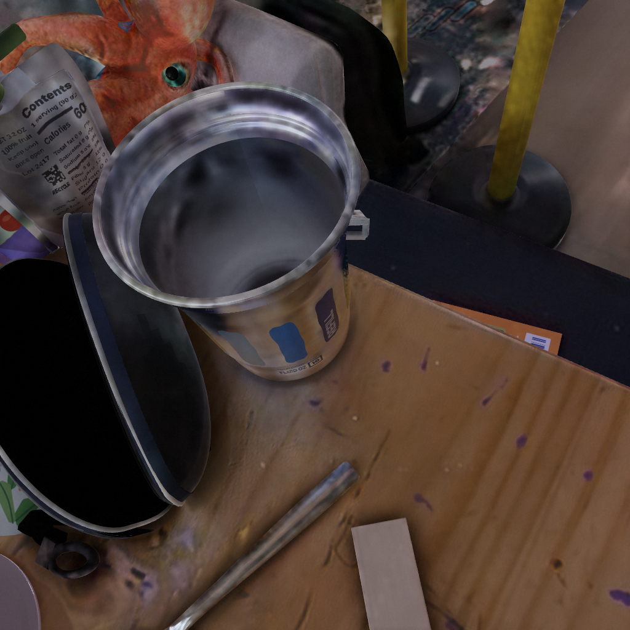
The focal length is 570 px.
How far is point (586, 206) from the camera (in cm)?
137.8
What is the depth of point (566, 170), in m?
1.430
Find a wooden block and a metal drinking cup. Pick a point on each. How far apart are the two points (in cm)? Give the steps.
Wooden block: at (401, 598), depth ≈ 23.3 cm
Metal drinking cup: at (217, 160), depth ≈ 24.6 cm
Offset in the image plane ≈ 20.0 cm
Depth offset = 24.6 − 23.3 = 1.3 cm
Distance = √(offset in the image plane² + depth offset²) = √(20.0² + 1.3²) = 20.0 cm
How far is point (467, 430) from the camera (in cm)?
27.3
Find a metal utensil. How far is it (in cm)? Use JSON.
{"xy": [286, 525], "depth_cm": 25.9}
